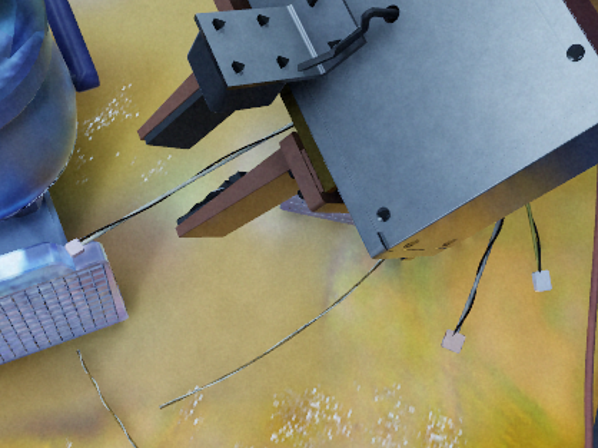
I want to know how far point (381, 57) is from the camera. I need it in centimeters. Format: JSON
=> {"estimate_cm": 24.4}
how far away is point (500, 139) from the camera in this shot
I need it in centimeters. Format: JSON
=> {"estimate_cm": 22.2}
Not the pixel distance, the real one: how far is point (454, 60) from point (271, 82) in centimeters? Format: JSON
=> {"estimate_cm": 5.4}
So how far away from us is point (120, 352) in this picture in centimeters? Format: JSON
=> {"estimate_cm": 40.2}
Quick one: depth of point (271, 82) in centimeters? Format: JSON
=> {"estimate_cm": 24.3}
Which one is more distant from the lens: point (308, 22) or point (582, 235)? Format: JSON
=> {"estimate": "point (582, 235)"}
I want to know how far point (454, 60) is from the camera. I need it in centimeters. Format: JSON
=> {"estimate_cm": 23.0}
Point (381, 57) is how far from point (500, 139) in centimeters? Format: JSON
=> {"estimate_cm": 4.5}
